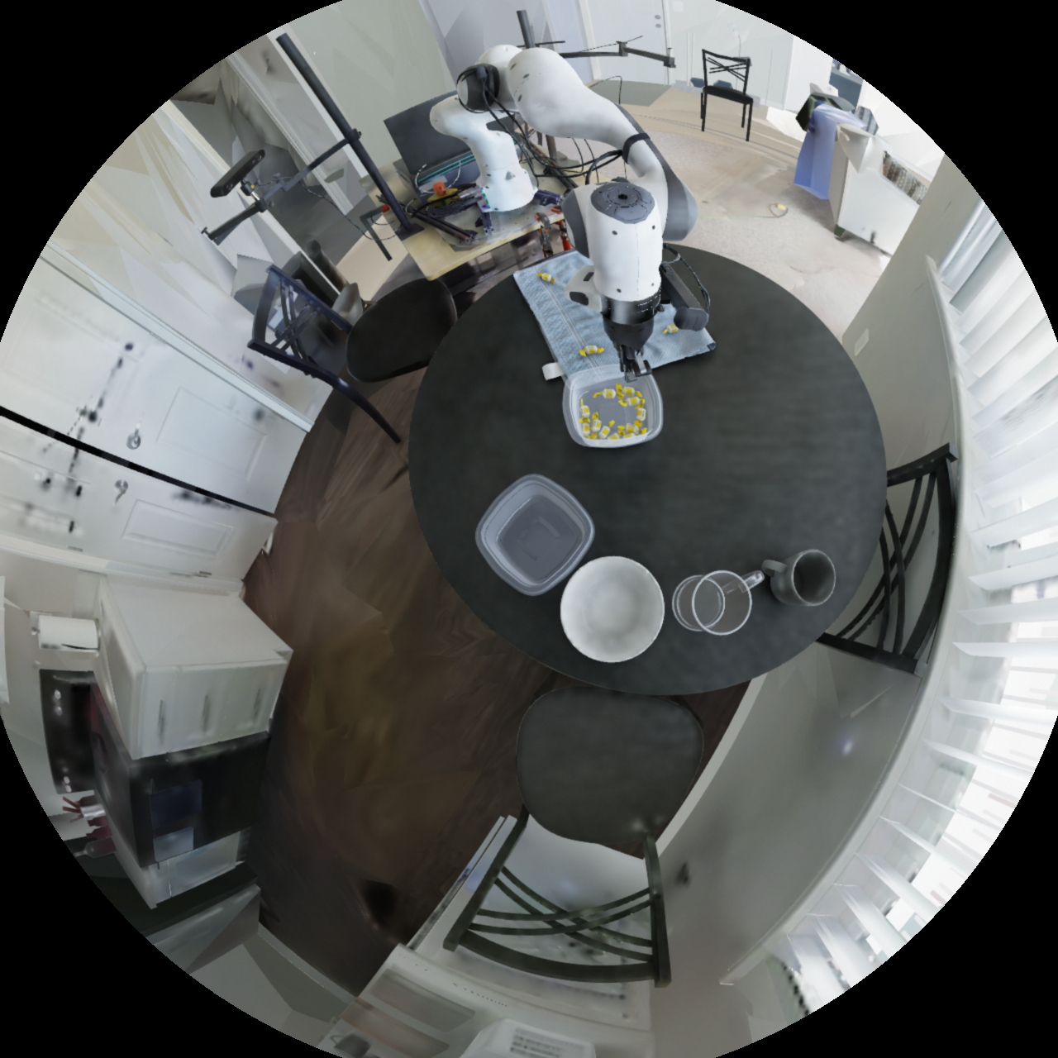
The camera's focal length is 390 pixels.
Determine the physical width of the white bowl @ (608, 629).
16.0cm
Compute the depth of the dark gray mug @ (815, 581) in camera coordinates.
52.7cm
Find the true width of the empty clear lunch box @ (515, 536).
18.0cm
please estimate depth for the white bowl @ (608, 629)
62.8cm
